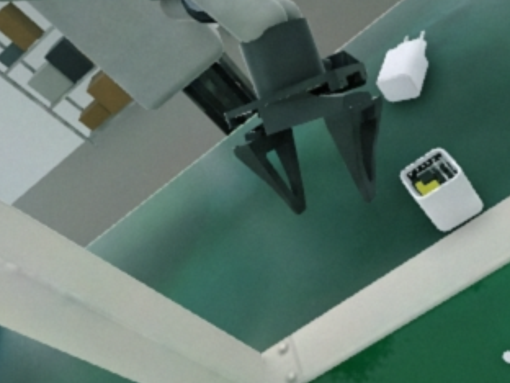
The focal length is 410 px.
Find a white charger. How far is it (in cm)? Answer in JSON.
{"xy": [398, 64], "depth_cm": 42.9}
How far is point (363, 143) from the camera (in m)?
0.321
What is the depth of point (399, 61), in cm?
43.1
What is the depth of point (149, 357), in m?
0.262
